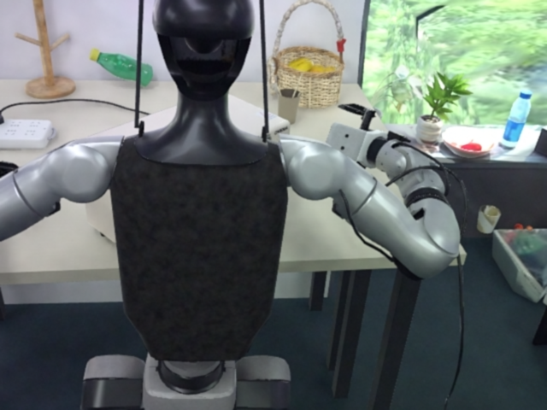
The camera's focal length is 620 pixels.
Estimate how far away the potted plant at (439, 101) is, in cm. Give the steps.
Physical span ≈ 26.8 cm
Edges: (415, 134), (460, 74)
Span in pixels = sqrt((460 - 415)^2 + (134 - 74)^2) = 75 px
Depth = focal length * physical span / span in pixels = 620 * 26.8 / 75 = 221.5 cm
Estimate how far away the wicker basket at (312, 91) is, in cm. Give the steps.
Physical span ≈ 17.0 cm
Edges: (272, 51), (342, 55)
Span in pixels = sqrt((342 - 272)^2 + (55 - 51)^2) = 70 px
Depth = focal length * physical span / span in pixels = 620 * 17.0 / 70 = 150.6 cm
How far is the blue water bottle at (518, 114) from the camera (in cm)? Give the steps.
Physical span ≈ 21.9 cm
Edges: (507, 145), (527, 90)
Span in pixels = sqrt((527 - 507)^2 + (145 - 90)^2) = 59 px
Depth = focal length * physical span / span in pixels = 620 * 21.9 / 59 = 230.1 cm
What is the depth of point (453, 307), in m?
2.096
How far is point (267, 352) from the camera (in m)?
1.882
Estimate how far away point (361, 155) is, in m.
0.970
